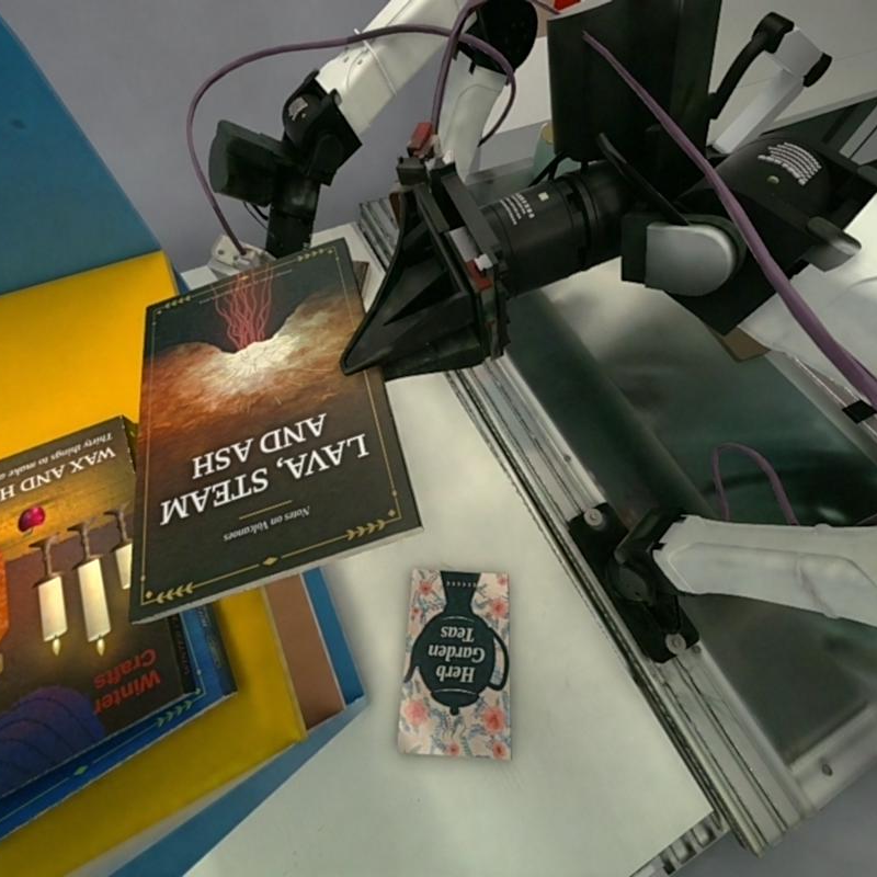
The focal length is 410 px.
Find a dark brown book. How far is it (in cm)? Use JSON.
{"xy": [250, 440], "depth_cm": 22.2}
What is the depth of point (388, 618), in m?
0.538
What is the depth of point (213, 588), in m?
0.192
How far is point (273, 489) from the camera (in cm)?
20.7
